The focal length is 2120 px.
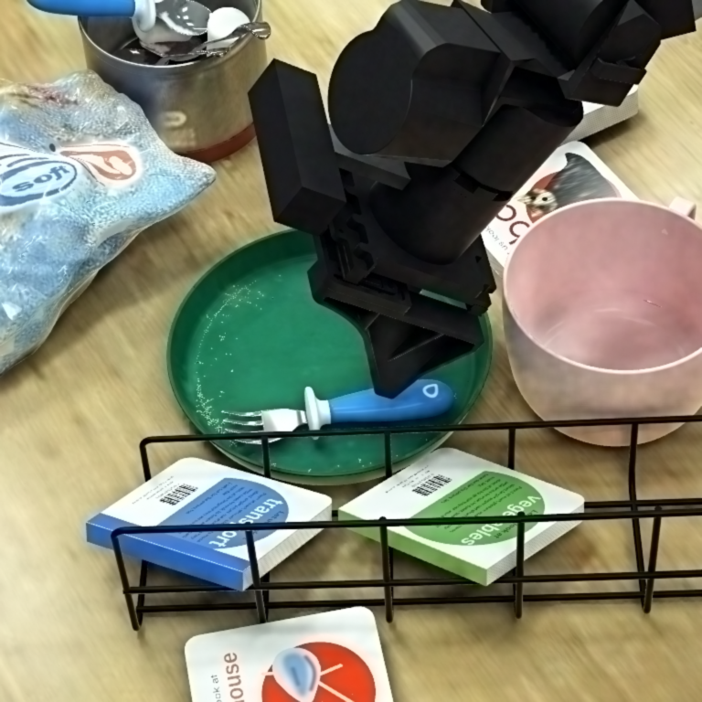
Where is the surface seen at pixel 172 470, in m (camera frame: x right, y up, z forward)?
(-0.098, -0.065, 1.161)

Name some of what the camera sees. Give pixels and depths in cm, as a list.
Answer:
- black wire rack (656, 514): 101.8 cm
- blue fork (422, 399): 118.2 cm

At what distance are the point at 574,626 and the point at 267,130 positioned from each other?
0.308m

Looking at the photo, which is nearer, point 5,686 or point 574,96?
point 574,96

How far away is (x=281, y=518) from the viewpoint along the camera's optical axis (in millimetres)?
1110

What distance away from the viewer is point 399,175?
1.034 m

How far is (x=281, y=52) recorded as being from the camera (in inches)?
54.90

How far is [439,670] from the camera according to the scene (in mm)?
1095

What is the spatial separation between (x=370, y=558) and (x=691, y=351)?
22.5 centimetres

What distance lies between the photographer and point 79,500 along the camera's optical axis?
1.172m

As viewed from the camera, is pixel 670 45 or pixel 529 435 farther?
pixel 670 45

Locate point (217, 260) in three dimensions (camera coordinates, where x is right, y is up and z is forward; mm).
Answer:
(-81, 54, 1281)

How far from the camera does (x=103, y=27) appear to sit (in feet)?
4.409

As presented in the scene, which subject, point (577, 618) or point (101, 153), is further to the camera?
point (101, 153)

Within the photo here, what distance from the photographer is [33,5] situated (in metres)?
1.272

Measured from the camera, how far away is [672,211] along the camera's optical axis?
117.1cm

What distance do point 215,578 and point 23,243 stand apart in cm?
24.6

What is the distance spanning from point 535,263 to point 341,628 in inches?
9.48
